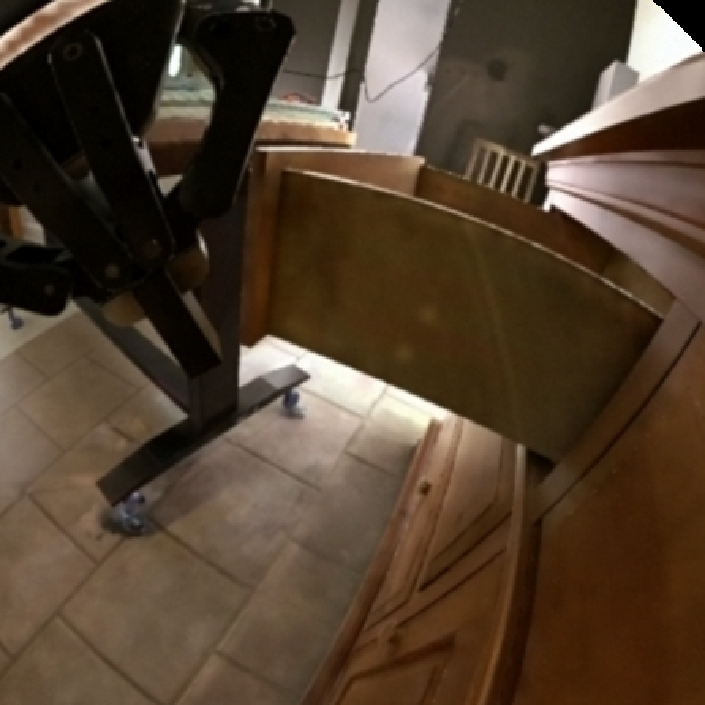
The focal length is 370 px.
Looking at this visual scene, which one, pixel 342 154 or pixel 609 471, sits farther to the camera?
pixel 342 154

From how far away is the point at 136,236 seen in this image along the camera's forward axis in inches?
3.14

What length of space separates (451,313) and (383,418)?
0.946 metres

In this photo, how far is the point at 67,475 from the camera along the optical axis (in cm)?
68.8

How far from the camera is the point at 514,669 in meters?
0.131

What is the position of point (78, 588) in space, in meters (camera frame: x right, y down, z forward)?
(-0.549, 0.467, 0.489)

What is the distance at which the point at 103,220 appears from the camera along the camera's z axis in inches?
3.00

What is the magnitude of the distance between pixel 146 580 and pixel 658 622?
0.808 meters

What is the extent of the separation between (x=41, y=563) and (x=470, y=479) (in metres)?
0.853

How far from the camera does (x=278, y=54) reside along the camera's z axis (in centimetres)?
7.1

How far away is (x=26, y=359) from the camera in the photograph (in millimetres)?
951

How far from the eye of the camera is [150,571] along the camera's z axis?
583mm

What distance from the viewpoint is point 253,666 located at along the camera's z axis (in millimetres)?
492

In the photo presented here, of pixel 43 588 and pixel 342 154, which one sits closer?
pixel 342 154

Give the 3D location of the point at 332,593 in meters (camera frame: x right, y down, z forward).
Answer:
(-0.028, 0.501, 0.661)

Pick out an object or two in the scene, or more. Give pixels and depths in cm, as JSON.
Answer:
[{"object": "wooden furniture", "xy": [424, 530], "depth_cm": 49.5}]

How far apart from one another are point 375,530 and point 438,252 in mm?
770

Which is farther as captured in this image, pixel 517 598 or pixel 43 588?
pixel 43 588
